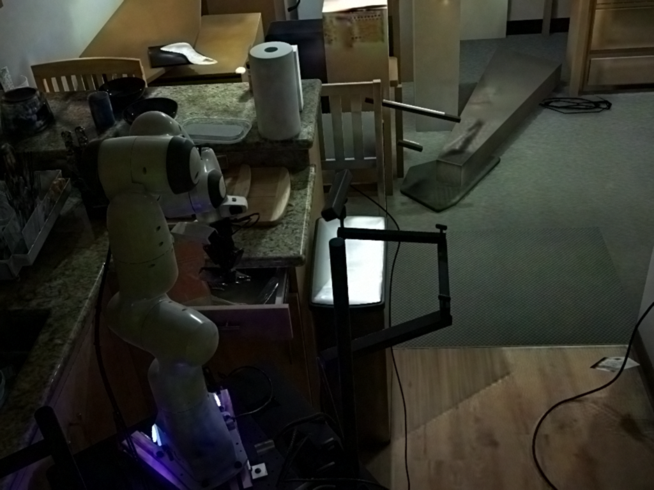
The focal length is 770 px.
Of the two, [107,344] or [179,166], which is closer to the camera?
[179,166]

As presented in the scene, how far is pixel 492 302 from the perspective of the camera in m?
3.208

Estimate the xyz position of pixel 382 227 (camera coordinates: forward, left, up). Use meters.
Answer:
(2.578, -0.186, 0.059)

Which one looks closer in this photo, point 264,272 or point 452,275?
point 264,272

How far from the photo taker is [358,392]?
2.488 metres

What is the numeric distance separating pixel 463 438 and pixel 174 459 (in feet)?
4.247

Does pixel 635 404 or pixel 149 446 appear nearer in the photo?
pixel 149 446

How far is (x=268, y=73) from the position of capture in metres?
2.331

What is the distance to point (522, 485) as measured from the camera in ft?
8.131

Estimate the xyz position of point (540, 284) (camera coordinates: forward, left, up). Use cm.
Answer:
(327.3, -91.3, -17.1)

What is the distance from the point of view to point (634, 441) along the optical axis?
101.77 inches

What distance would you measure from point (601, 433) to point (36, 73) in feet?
8.125

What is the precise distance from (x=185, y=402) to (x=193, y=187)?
0.468 meters

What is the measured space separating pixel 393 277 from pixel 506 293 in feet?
1.618

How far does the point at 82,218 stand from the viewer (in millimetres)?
2395

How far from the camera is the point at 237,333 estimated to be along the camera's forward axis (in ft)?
6.898

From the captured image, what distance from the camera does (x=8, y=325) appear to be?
6.825ft
